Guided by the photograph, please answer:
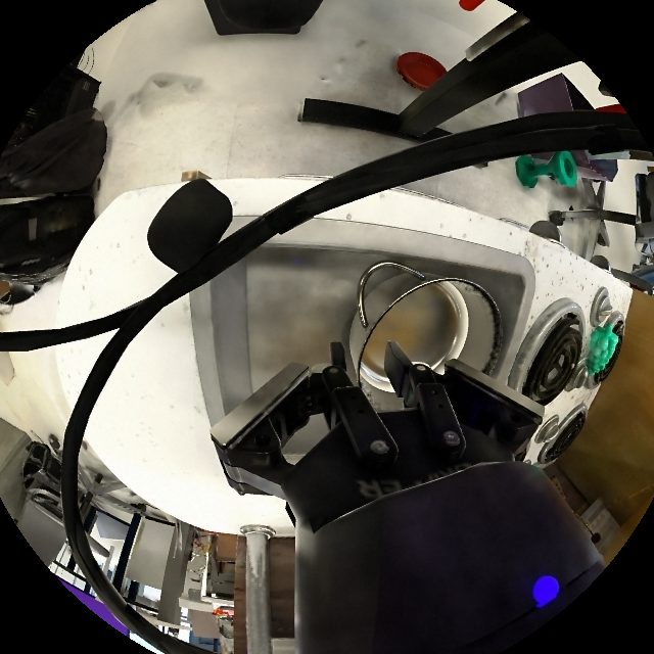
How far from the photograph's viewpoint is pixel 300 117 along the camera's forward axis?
527 mm

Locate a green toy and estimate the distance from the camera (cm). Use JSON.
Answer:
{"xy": [598, 354], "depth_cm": 18.5}

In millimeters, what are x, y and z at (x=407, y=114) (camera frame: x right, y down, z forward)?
(203, -537, 464)

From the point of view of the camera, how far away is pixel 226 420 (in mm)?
79

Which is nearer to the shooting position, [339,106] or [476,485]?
[476,485]

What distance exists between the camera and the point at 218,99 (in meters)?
0.466

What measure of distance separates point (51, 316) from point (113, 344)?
1.205 meters

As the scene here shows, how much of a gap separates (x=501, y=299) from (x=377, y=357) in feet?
0.418

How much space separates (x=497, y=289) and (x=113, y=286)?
0.294 metres

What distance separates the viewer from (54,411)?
0.746 meters

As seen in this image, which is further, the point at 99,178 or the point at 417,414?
the point at 99,178

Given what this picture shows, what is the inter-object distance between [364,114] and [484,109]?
0.498 metres

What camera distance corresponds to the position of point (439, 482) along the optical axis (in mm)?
37

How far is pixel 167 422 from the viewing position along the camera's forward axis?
0.163 metres

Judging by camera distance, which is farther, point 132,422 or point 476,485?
point 132,422

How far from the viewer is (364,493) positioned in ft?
0.198

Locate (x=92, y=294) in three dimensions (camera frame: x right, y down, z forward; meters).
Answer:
(-0.160, -0.022, 0.120)

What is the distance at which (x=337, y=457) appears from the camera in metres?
0.074
